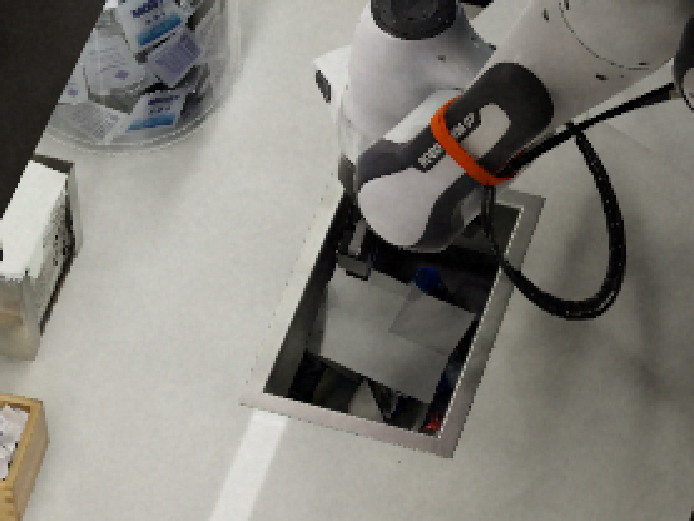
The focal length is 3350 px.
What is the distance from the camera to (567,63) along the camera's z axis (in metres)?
2.46

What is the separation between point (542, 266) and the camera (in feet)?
9.57

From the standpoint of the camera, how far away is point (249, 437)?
9.233 ft

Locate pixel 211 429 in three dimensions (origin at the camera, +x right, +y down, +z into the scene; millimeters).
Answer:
(-114, 142, 2819)

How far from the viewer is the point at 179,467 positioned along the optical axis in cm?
279.7

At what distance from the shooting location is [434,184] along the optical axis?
101.63 inches

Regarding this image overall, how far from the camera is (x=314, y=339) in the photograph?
2.95 meters

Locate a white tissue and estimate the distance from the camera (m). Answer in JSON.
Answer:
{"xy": [402, 346], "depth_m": 2.989}

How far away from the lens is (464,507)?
2769 mm

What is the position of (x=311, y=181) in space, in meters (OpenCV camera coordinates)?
(-0.031, -0.070, 2.978)

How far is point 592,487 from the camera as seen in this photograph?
277.8 centimetres

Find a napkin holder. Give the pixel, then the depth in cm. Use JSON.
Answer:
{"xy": [8, 309], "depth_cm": 281.0}
